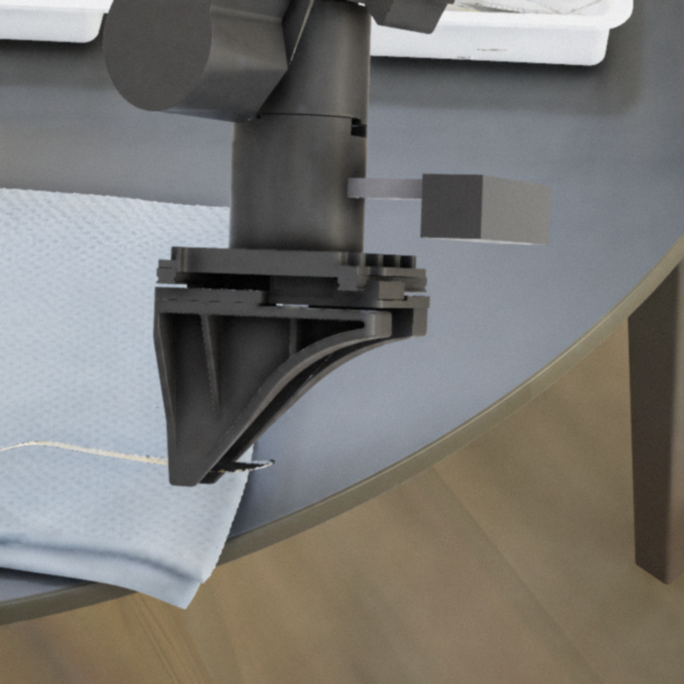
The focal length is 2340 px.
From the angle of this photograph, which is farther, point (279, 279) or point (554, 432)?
point (554, 432)

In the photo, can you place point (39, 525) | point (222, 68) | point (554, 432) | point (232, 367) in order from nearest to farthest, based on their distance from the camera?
point (222, 68)
point (232, 367)
point (39, 525)
point (554, 432)

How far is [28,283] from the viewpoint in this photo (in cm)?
114.4

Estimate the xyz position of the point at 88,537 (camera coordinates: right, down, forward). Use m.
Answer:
(-0.113, 0.087, 1.043)

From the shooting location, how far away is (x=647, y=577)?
1937 mm

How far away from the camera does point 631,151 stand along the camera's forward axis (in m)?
1.21

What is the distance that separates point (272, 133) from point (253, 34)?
57 mm

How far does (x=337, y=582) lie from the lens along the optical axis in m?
1.94

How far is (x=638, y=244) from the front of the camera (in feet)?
3.83

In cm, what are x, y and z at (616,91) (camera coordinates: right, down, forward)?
(14.6, -13.3, 123.9)

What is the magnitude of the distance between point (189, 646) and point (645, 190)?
83.1 cm

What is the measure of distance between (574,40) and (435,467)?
834 mm

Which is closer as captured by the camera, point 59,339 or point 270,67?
point 270,67

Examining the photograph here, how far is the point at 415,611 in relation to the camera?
1920mm

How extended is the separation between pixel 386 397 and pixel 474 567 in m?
0.86

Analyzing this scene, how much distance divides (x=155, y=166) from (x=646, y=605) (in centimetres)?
84.4

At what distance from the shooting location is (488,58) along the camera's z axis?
124.7cm

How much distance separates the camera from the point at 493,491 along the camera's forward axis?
1999 mm

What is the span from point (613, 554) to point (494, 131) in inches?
31.44

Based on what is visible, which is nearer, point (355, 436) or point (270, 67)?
point (270, 67)

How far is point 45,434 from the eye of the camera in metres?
1.08

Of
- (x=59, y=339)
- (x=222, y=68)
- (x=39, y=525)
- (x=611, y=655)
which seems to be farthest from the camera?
(x=611, y=655)

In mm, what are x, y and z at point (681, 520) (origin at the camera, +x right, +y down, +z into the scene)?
(272, 143, 1874)
